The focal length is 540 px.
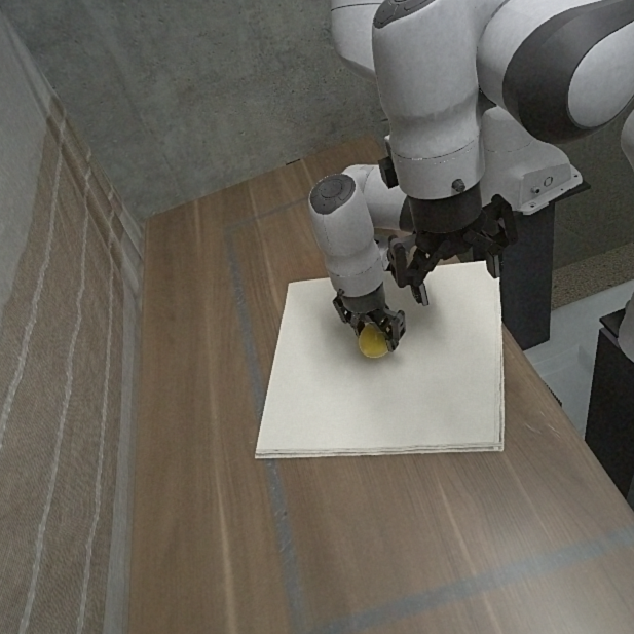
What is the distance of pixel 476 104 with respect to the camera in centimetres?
49.6

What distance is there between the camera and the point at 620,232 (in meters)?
2.118

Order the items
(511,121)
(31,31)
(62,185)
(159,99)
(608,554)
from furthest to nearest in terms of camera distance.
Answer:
(159,99)
(31,31)
(62,185)
(511,121)
(608,554)

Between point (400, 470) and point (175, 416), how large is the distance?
0.459 meters

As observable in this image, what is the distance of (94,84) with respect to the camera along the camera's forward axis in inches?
53.98

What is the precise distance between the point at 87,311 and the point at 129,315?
0.215 m

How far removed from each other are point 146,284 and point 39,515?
0.770 metres

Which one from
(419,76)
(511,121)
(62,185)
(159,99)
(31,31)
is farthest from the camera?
(159,99)

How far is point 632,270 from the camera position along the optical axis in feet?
6.788

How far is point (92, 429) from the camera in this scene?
0.919 meters

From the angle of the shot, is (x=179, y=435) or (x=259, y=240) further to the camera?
(x=259, y=240)

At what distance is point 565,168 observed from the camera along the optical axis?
1160 millimetres

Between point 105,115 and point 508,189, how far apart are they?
1.043 m

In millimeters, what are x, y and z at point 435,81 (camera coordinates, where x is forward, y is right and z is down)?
(450, 99, -197)

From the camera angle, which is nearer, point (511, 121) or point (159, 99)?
point (511, 121)

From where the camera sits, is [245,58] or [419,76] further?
[245,58]

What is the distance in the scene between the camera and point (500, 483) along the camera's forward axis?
0.783 m

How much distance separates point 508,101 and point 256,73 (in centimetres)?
115.1

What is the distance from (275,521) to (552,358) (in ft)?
3.201

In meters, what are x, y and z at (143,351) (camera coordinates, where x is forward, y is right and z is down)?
(1.206, -0.392, 0.079)

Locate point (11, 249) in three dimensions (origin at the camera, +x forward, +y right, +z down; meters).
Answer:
(0.875, -0.499, -0.111)

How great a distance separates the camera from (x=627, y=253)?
2.135 meters

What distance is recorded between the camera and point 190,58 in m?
1.378
